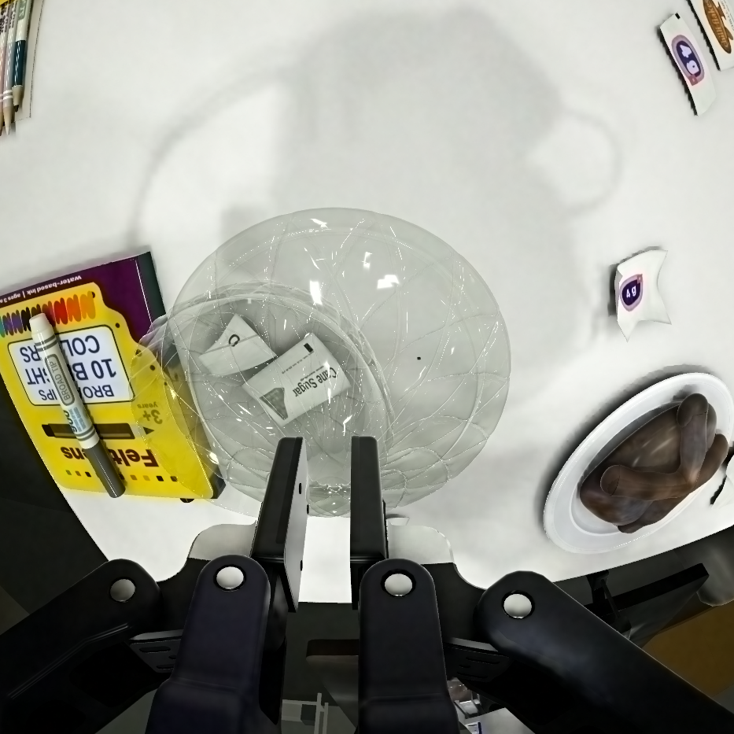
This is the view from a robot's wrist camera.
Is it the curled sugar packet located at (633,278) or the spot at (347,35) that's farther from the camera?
The curled sugar packet located at (633,278).
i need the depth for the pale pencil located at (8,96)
122 mm.
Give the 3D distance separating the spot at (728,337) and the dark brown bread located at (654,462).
111 mm.
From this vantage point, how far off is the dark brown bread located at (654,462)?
217 mm.
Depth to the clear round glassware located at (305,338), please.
105 mm.
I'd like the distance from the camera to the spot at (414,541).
69 mm.
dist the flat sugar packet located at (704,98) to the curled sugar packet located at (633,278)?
125 mm.
